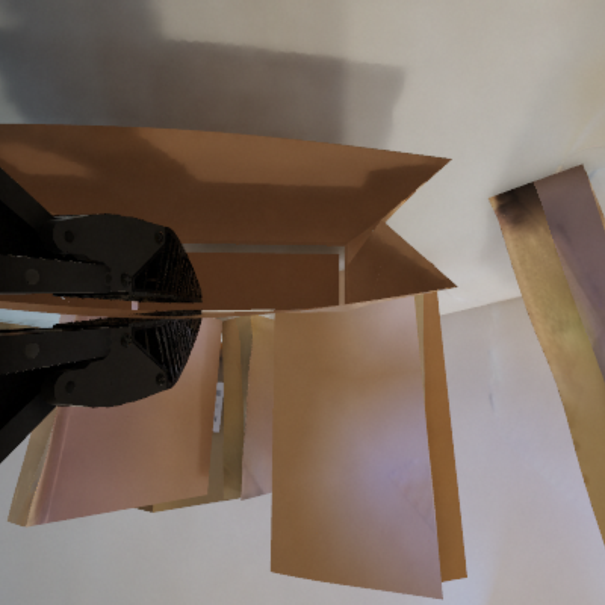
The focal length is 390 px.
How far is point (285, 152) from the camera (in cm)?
16.0
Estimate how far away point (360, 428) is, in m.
0.42
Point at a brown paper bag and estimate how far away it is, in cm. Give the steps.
Location: (350, 404)
Edges: (272, 462), (453, 444)
Span in the image = √((453 − 272)² + (462 − 444)²) = 182 px
True span ≈ 21.5 cm
Distance from the camera = focal length × true span ÷ span in the image = 390 × 21.5 ÷ 182 = 46.1 cm
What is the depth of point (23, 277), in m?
0.09
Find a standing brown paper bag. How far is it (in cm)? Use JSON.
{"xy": [581, 324], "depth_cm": 29.8}
